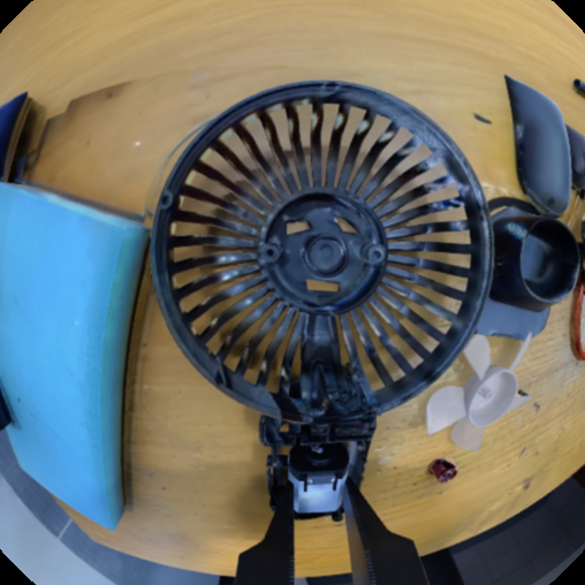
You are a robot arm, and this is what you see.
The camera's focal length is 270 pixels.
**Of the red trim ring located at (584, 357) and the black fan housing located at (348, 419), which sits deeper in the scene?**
The red trim ring.

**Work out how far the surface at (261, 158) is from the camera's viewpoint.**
6 cm.

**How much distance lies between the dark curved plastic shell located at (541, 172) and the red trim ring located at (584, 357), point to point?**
11 cm.

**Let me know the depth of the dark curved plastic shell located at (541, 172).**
6 cm.

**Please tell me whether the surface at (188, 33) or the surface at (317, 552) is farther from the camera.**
The surface at (317, 552).

